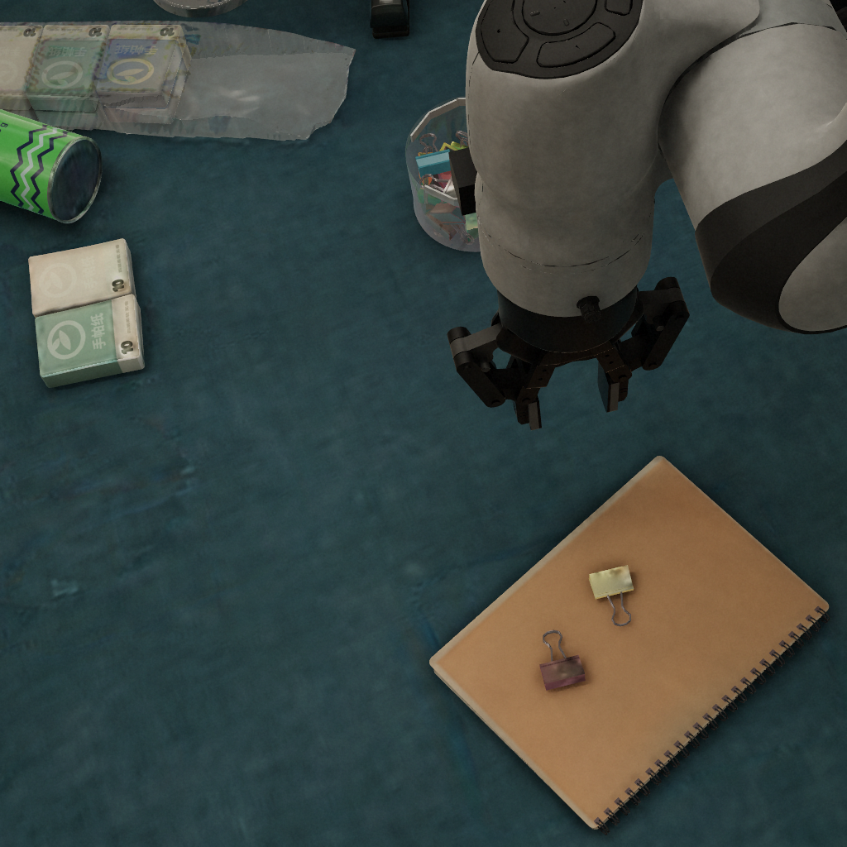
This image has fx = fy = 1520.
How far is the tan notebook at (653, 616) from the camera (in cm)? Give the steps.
Real span ≈ 20.7 cm
Edge pixels: (513, 751), (744, 529)
Span in the image = √((744 - 513)² + (751 - 529)²) = 320 px
Depth = focal length × real span / span in the image = 1520 × 20.7 / 320 = 98.3 cm
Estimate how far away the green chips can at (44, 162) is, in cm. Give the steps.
Real span ≈ 6.5 cm
Edge pixels: (29, 210), (56, 127)
Span in the image = √((56 - 29)² + (210 - 127)²) = 87 px
Depth = focal length × real span / span in the image = 1520 × 6.5 / 87 = 113.6 cm
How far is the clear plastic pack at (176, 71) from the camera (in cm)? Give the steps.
Real span ≈ 9.3 cm
Edge pixels: (174, 136), (178, 20)
Span in the image = √((178 - 174)² + (136 - 20)²) = 116 px
Depth = focal length × real span / span in the image = 1520 × 9.3 / 116 = 121.9 cm
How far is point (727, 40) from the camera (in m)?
0.660
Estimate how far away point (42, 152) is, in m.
1.113
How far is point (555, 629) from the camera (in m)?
0.958
